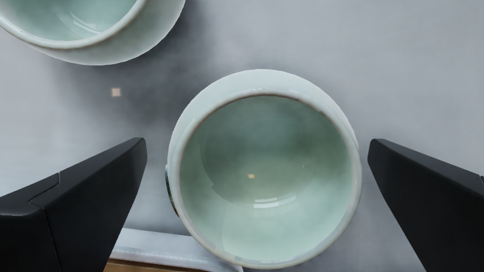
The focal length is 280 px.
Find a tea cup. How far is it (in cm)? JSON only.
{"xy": [278, 166], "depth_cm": 12.1}
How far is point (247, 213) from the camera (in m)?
0.117
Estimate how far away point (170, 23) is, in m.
0.095
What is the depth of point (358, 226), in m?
0.128
